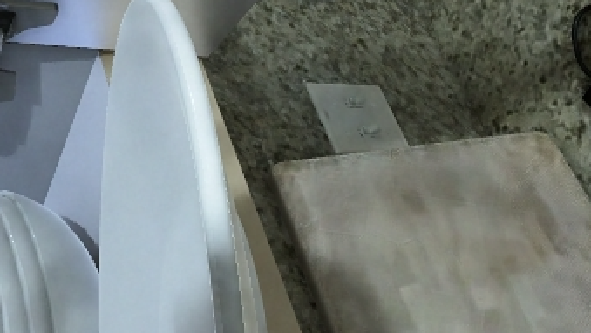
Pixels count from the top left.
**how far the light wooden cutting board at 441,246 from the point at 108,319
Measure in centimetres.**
59.5

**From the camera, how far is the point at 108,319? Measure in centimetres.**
29.9

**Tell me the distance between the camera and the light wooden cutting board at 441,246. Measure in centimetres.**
84.9

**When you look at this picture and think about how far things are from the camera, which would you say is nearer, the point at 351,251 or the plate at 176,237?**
plate at 176,237

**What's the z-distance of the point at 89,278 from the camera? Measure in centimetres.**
41.9

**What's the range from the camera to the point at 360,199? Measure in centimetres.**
85.6

